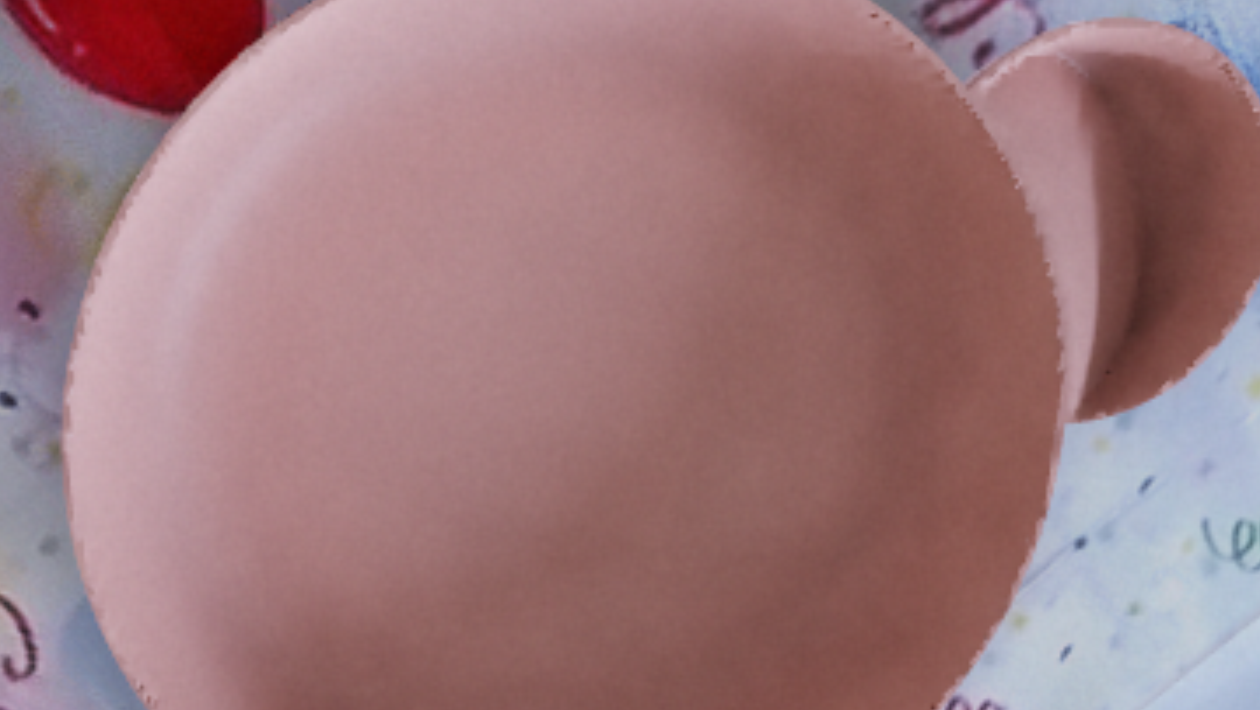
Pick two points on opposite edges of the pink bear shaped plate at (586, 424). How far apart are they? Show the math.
Physical size ≈ 17.4 cm
Opposite edges: (200, 91), (986, 648)
Size in the image = √((986 − 200)² + (648 − 91)²) = 963 px
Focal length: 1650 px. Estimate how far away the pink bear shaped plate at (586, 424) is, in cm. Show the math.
Depth = focal length × physical size / size in the image = 1650 × 17.4 / 963 = 29.8 cm
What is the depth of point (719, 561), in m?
0.329
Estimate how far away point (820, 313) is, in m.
0.313
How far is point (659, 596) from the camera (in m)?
0.329
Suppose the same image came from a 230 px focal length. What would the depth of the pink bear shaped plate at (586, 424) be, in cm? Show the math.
Depth = focal length × physical size / size in the image = 230 × 17.4 / 963 = 4.2 cm
